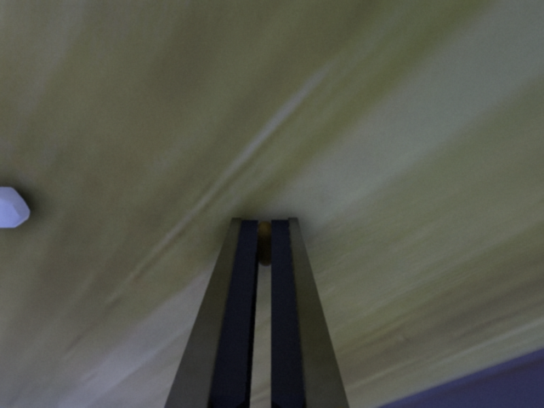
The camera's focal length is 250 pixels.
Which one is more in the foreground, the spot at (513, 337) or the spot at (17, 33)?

The spot at (17, 33).

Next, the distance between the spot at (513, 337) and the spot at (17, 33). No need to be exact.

0.29m.

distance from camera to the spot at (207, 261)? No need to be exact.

0.13m.

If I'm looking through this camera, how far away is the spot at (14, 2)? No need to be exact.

0.07m.

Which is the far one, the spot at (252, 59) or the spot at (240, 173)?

The spot at (240, 173).

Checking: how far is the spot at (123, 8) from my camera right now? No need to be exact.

0.07m.

